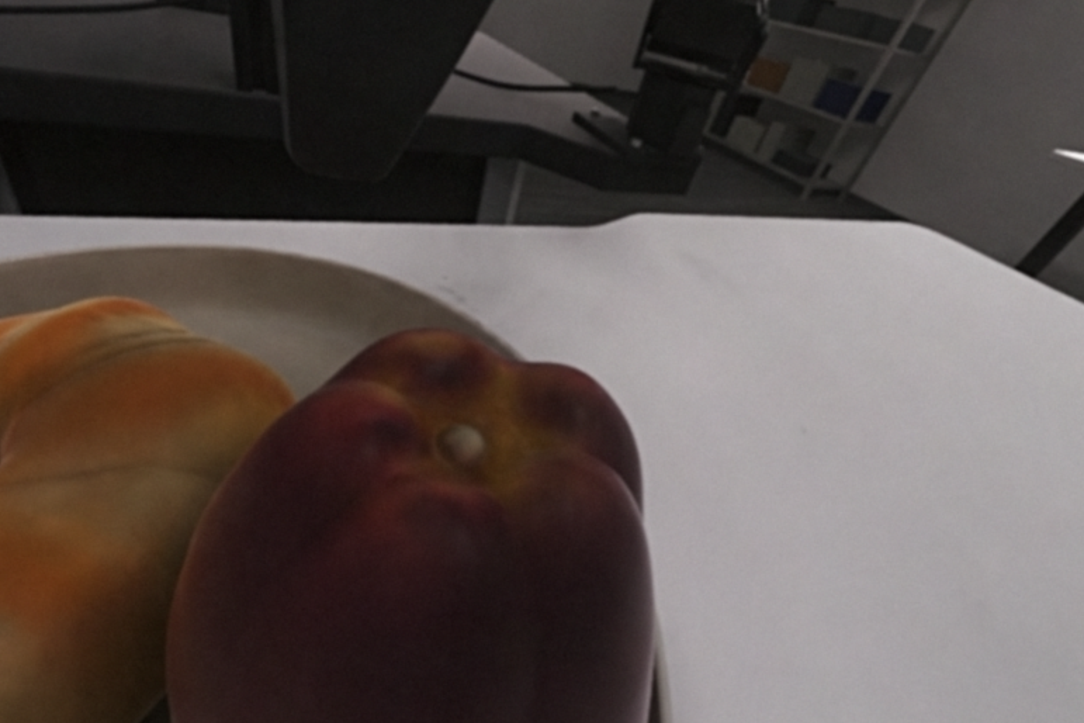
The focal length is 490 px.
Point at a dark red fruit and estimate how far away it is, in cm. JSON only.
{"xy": [395, 507], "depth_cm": 4.8}
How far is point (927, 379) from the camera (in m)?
0.26
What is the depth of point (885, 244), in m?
0.43
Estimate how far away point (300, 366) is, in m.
0.17
